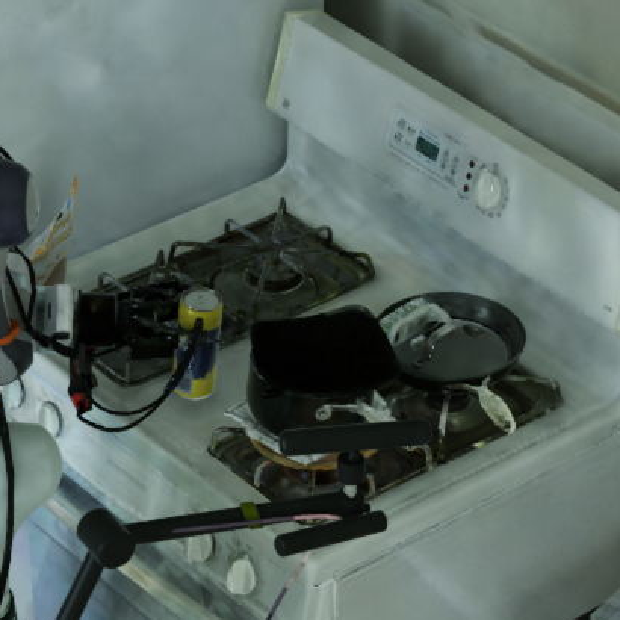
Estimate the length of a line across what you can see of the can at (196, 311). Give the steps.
Real size ≈ 5.7 cm
Endpoints: (178, 310), (222, 314)
Apparent size = √((222 - 178)² + (314 - 310)²) = 44 px
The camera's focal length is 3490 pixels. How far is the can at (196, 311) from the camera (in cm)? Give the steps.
Depth = focal length × real size / apparent size = 3490 × 5.7 / 44 = 452.1 cm
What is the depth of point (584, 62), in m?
4.81
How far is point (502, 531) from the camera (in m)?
4.55
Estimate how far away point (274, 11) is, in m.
5.00
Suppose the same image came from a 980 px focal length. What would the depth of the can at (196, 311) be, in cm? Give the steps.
Depth = focal length × real size / apparent size = 980 × 5.7 / 44 = 127.0 cm
